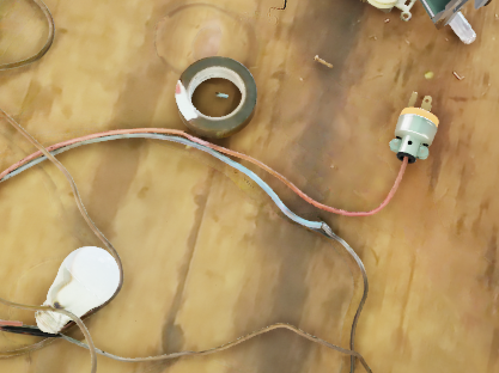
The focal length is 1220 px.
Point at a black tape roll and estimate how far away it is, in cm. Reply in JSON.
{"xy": [241, 121], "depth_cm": 99.6}
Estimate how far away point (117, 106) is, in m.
1.028
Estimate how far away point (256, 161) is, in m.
0.991
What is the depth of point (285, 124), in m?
1.011
